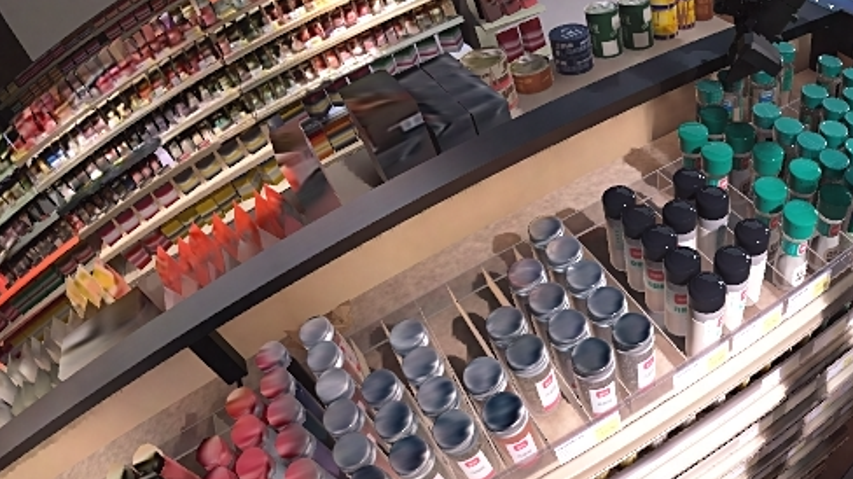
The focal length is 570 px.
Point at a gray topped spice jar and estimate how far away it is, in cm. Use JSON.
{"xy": [520, 354], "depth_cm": 55.8}
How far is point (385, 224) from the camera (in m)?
0.722
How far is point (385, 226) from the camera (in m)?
0.724
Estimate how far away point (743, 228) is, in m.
0.566
